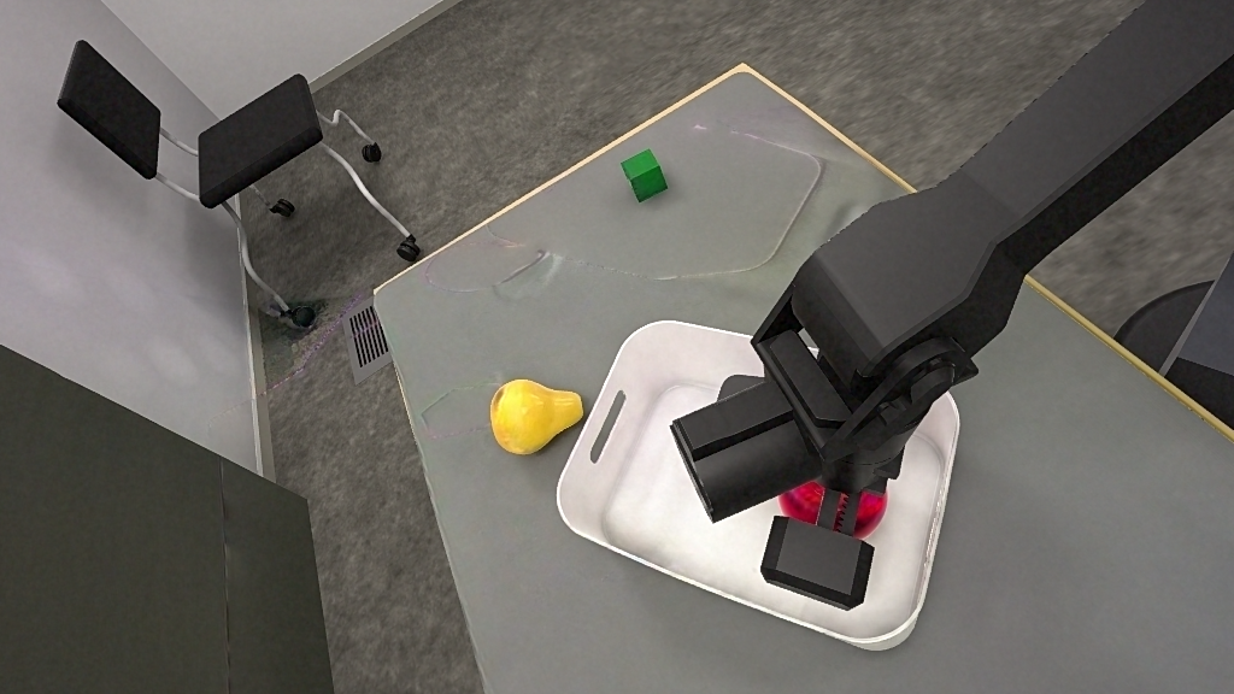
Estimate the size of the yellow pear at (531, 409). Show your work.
Actual size ~ 7.8 cm
Edges: (495, 436), (558, 390)
Size in pixels = sqrt((558 - 495)**2 + (436 - 390)**2) = 78 px
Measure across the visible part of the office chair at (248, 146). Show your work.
Actual size ~ 53.8 cm
Edges: (198, 202), (308, 83)
Size in pixels = sqrt((308 - 198)**2 + (202 - 83)**2) = 162 px
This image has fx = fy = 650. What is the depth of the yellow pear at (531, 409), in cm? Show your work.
Depth = focal length * actual size / size in pixels = 650 * 7.8 / 78 = 65.0 cm
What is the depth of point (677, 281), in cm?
74.4
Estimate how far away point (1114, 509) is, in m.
0.48
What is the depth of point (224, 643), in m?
1.25
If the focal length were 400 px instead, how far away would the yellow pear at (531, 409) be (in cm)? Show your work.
Depth = focal length * actual size / size in pixels = 400 * 7.8 / 78 = 40.0 cm
